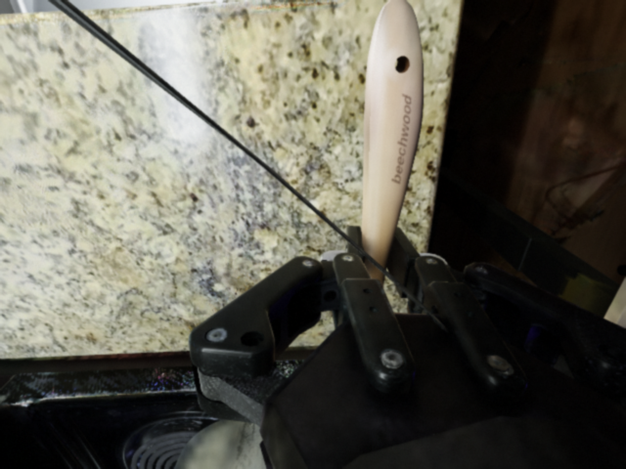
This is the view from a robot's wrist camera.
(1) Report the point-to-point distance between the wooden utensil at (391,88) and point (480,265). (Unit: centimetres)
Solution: 7.8
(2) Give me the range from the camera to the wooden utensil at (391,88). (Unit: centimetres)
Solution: 11.9
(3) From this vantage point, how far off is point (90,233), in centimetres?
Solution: 34.4
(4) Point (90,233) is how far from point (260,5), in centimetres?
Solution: 29.3
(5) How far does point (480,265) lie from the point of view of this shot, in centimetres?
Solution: 12.3
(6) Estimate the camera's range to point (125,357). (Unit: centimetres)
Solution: 43.8
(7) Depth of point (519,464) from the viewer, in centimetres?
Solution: 3.4
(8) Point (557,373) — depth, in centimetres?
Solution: 7.8
